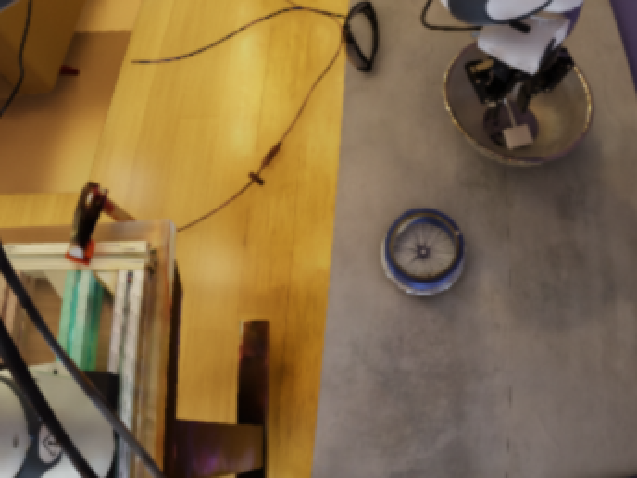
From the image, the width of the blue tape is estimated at 9.4 cm.
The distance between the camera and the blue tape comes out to 64.0 cm.
